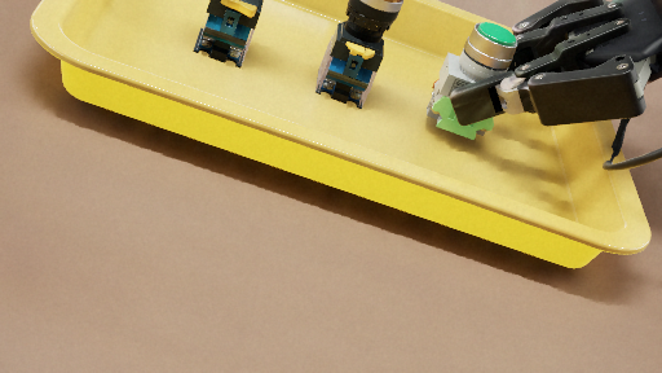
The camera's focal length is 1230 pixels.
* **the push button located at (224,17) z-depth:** 68 centimetres
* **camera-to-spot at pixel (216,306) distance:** 51 centimetres
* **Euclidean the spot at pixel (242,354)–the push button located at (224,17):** 26 centimetres
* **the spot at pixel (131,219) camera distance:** 54 centimetres
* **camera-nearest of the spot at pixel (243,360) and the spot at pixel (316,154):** the spot at pixel (243,360)
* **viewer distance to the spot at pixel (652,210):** 75 centimetres
